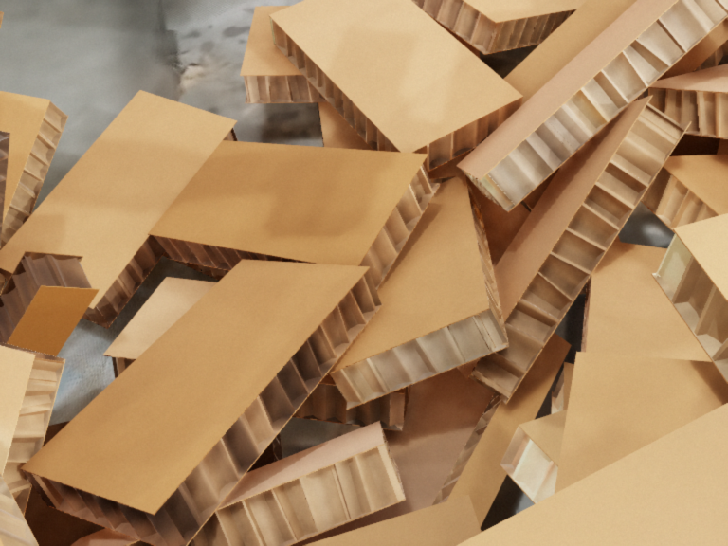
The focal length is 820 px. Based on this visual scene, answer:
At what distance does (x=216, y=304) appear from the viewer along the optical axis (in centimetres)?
46.9

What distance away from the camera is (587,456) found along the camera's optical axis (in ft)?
0.936

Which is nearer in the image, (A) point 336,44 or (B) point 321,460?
(B) point 321,460

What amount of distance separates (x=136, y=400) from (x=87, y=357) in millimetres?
185

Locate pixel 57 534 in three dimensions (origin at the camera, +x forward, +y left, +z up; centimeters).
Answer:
(47.6, 17.8, -15.2)

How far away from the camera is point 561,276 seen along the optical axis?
448mm

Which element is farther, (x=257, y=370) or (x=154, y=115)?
(x=154, y=115)

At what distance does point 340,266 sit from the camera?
1.515ft

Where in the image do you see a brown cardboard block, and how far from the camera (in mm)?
(592, 89), 467 mm

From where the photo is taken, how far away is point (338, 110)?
583 millimetres

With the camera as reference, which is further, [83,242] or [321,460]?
[83,242]

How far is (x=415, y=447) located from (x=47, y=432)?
232mm

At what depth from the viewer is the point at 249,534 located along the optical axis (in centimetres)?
37.2

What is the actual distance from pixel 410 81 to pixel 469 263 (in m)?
0.166

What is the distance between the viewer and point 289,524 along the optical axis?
36.8 cm

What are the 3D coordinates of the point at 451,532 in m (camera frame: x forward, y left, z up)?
(0.368, -0.039, -0.116)

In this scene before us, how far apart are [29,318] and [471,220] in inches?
10.15

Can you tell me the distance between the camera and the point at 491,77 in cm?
55.9
